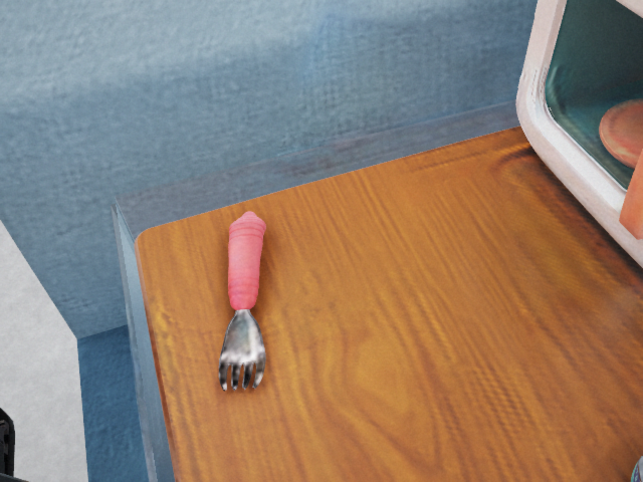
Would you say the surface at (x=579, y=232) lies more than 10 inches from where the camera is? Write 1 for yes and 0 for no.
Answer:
1
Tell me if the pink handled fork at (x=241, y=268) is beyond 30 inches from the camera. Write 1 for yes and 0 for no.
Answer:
0
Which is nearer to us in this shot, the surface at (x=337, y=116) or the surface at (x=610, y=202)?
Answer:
The surface at (x=610, y=202)
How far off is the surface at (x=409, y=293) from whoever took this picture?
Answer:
14.7 inches
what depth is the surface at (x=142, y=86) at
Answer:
17.7 inches
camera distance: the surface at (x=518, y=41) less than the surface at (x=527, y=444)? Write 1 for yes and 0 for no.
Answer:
0
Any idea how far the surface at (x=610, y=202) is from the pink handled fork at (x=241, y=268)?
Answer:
9.3 inches
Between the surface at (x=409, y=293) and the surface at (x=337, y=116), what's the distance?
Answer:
8.2 inches
